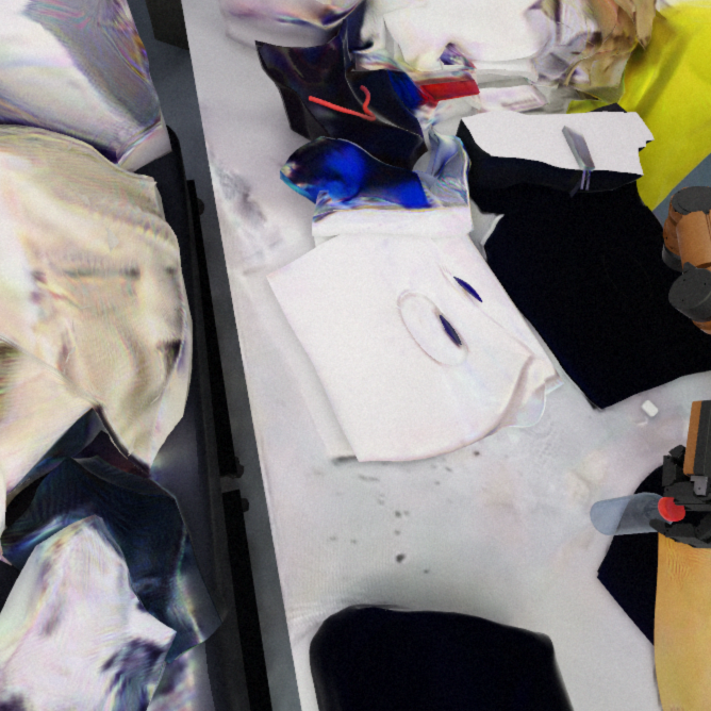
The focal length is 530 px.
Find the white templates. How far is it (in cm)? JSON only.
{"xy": [437, 387], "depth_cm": 116.0}
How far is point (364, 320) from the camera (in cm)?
121.2
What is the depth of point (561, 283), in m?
1.364
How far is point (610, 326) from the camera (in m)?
1.323
